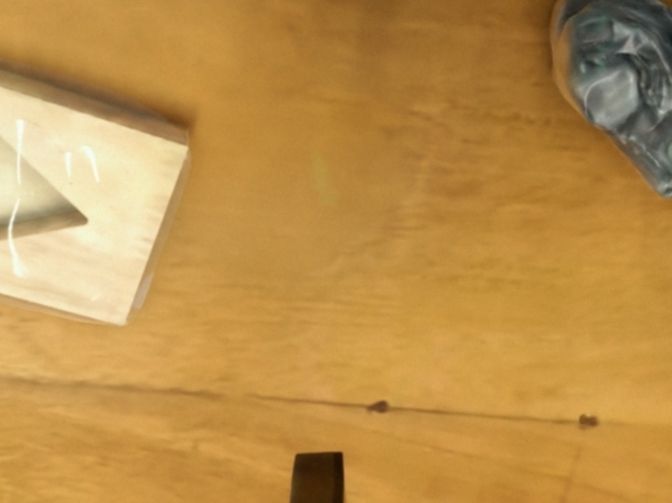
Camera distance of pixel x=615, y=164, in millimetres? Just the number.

304

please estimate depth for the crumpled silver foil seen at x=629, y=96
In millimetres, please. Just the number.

259

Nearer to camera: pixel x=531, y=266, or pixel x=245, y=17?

pixel x=245, y=17

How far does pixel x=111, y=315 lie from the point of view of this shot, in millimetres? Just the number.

283

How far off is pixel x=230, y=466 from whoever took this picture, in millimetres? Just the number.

327

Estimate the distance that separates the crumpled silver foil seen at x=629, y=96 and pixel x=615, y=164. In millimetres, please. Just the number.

47

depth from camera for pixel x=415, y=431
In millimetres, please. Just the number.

332

